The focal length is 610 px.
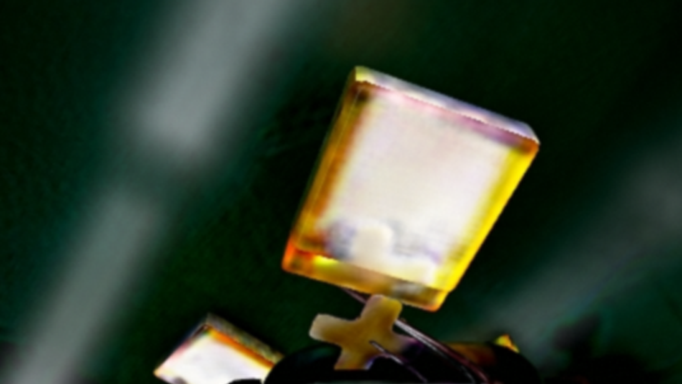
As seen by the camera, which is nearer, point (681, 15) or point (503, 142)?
point (503, 142)

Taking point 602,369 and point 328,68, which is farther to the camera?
point 602,369

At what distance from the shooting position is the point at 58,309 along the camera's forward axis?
15.0 centimetres

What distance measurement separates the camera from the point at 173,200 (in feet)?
0.436

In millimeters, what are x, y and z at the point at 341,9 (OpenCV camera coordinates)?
(0, -33, 111)

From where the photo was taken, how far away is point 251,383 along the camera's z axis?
0.097 meters

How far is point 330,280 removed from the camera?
0.083 meters

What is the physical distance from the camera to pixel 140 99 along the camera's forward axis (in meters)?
0.121

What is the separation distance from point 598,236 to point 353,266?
79mm

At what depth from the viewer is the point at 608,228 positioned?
0.445 feet

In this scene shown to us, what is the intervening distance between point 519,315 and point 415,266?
0.080 metres

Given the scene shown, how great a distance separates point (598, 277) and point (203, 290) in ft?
0.308

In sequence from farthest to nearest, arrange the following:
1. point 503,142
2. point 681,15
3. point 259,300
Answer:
point 259,300, point 681,15, point 503,142

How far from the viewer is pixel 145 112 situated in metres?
0.122

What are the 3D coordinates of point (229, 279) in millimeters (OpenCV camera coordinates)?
(-26, 21, 145)

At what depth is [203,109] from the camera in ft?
0.399

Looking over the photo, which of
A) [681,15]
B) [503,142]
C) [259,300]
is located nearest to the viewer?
[503,142]

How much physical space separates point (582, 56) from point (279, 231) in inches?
2.83

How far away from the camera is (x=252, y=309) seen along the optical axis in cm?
15.0

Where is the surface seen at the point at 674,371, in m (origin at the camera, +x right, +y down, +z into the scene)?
(0.088, 0.048, 0.160)

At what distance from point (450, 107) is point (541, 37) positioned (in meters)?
0.053
